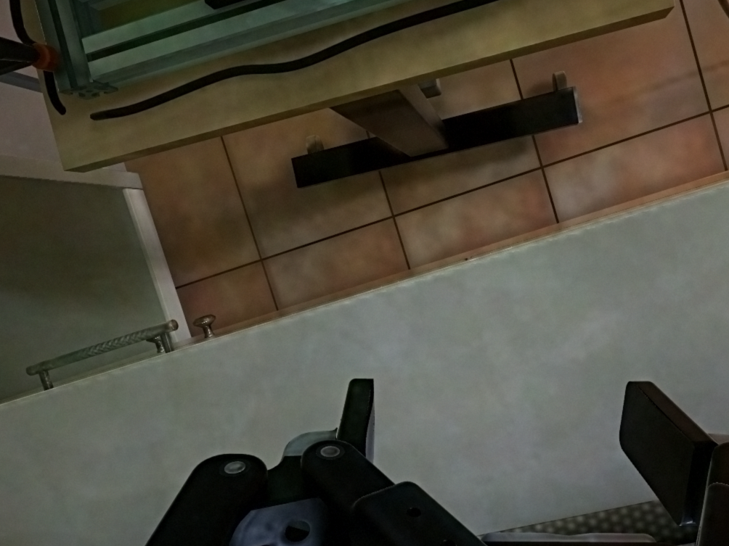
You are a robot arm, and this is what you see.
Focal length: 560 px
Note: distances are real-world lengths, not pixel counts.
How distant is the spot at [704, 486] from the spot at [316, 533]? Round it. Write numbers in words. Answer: Nine centimetres
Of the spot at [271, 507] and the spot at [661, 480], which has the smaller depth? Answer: The spot at [271, 507]
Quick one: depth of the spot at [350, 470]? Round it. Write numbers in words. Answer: Eleven centimetres
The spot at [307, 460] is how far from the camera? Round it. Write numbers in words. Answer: Eleven centimetres
